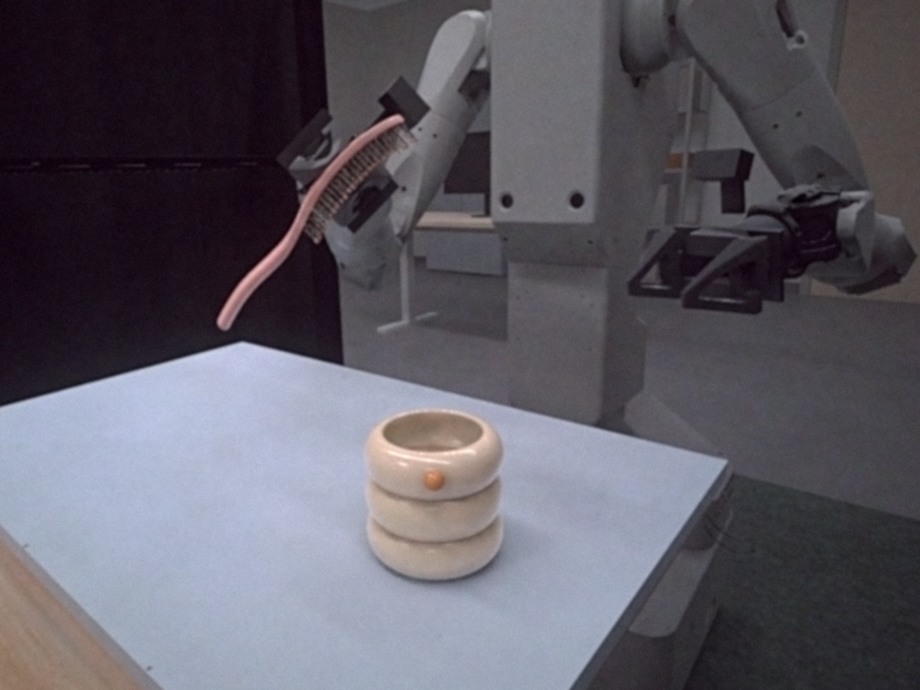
Taking depth into account, the cream ringed cup at (432,510) and the pink hairbrush at (261,272) are 23 cm apart.
The width of the cream ringed cup at (432,510) is 10 cm.
